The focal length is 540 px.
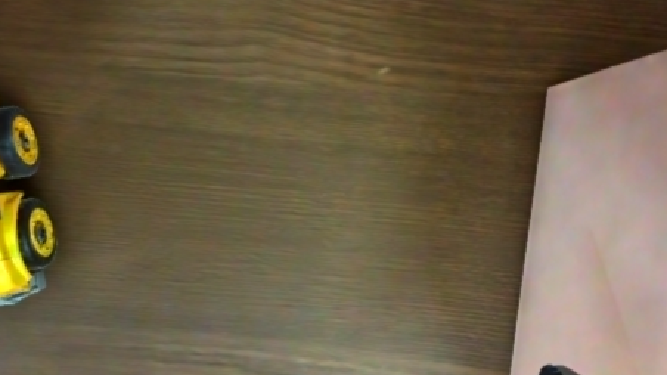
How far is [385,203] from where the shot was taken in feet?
0.861

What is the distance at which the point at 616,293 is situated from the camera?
0.201 metres

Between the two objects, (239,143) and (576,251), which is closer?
(576,251)

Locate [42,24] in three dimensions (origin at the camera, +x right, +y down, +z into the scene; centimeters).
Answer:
(-13.9, -7.8, 24.2)

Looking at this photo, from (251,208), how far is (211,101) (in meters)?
0.055

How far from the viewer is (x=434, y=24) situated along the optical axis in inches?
10.39

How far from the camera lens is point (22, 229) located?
213 mm

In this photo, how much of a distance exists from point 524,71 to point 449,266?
0.329 ft

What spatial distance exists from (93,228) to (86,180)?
0.023 m

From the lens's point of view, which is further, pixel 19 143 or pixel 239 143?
pixel 239 143

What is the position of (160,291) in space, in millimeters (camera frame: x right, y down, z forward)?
(-84, 50, 251)

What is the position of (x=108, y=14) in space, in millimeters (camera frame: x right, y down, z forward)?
(-108, -83, 246)

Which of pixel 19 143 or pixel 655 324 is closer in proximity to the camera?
pixel 655 324

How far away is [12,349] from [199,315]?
0.301 ft

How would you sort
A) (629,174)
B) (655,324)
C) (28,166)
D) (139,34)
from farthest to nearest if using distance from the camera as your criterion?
1. (139,34)
2. (28,166)
3. (629,174)
4. (655,324)

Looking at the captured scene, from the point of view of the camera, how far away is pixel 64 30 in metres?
0.244

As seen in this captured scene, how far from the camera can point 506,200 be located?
26.9 centimetres

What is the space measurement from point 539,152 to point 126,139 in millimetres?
199

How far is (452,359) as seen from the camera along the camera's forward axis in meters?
0.267

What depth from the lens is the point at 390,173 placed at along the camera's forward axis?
0.263 metres

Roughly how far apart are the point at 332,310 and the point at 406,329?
3.7cm

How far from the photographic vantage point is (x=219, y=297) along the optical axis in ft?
0.833

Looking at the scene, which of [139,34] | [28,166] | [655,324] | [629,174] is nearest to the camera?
[655,324]
